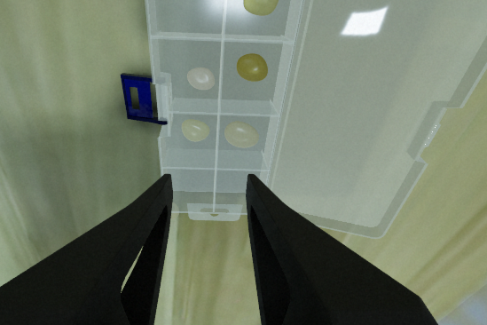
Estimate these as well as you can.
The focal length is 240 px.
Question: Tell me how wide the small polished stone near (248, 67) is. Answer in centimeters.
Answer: Approximately 1.5 cm

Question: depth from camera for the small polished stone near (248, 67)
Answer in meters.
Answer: Approximately 0.121 m

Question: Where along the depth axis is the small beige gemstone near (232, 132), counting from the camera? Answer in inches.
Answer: Approximately 5.4 in

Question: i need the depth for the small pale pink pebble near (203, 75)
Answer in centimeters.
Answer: Approximately 12.3 cm

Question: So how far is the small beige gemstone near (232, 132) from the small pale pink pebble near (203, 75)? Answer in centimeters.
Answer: Approximately 3.6 cm

